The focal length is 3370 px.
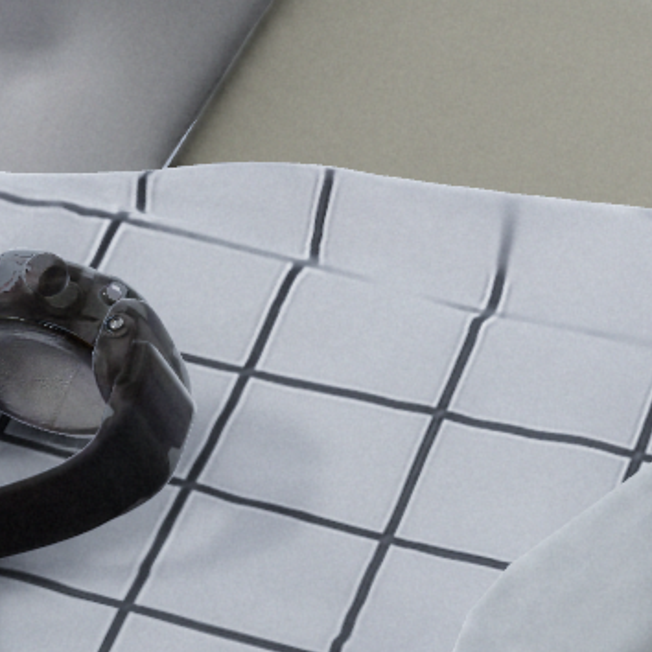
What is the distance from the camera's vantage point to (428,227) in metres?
0.812

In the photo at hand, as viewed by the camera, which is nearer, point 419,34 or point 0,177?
point 0,177

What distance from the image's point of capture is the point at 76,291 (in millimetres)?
725

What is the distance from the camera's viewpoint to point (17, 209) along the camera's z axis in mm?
820

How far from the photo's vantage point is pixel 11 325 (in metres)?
0.725

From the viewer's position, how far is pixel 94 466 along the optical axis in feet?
2.334

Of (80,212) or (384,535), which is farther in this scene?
(80,212)

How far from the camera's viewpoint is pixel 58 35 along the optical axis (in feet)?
3.720

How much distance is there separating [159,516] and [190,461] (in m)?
0.019

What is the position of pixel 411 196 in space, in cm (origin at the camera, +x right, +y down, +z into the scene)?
(2.1, -3.1, 81.7)

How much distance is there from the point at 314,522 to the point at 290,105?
52.3 cm

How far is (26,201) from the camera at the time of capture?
2.697ft

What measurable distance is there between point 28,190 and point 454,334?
0.382ft

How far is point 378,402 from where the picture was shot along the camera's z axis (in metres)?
0.771

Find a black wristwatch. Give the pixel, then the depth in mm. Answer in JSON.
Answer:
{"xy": [81, 328], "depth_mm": 722}

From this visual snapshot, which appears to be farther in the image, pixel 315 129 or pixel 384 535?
pixel 315 129

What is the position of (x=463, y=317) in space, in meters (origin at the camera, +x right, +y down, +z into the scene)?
(0.032, -0.002, 0.789)

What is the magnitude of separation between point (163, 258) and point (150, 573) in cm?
10.0
